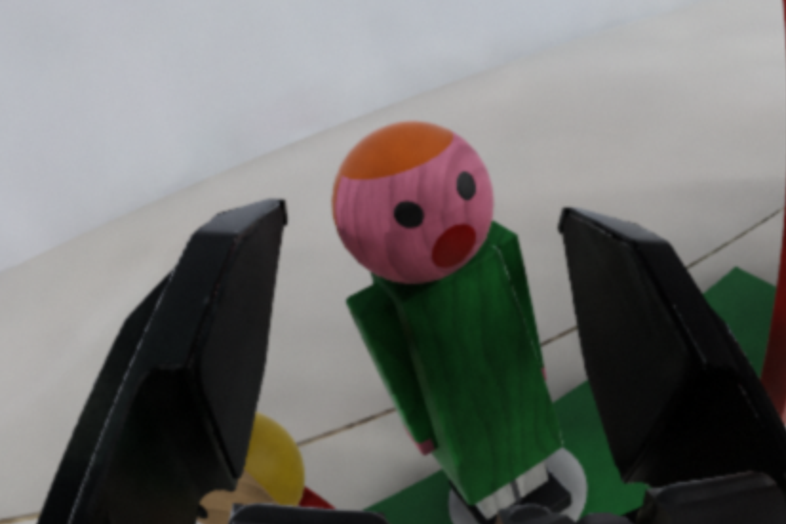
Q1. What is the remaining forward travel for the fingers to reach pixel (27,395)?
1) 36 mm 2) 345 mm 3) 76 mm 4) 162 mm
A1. 3)

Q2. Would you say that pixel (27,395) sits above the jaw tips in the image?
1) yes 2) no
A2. 2)

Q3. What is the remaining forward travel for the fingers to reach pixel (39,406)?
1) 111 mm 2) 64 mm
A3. 2)

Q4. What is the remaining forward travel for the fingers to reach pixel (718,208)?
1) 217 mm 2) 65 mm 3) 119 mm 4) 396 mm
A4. 3)

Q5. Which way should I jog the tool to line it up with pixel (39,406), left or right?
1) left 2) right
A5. 1)

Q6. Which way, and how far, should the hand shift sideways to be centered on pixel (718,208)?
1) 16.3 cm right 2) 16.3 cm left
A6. 1)

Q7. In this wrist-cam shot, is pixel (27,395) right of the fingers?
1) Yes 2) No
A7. 2)

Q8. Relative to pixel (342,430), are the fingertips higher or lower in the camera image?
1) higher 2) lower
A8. 1)

